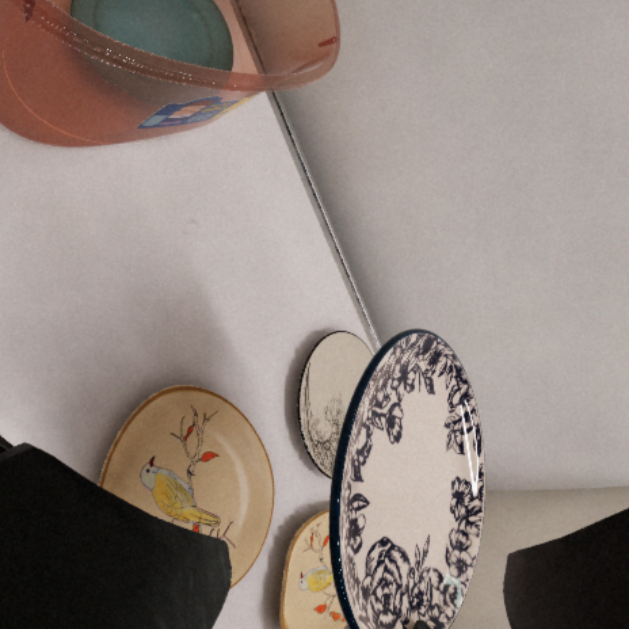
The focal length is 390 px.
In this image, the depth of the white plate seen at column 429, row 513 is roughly 24 centimeters.
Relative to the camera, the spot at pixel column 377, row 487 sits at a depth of 20 centimeters.
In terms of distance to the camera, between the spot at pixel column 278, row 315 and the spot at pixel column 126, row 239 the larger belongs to the spot at pixel column 278, row 315.
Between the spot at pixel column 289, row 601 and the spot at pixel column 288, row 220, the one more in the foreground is the spot at pixel column 289, row 601.
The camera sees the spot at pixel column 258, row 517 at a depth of 38 centimeters.
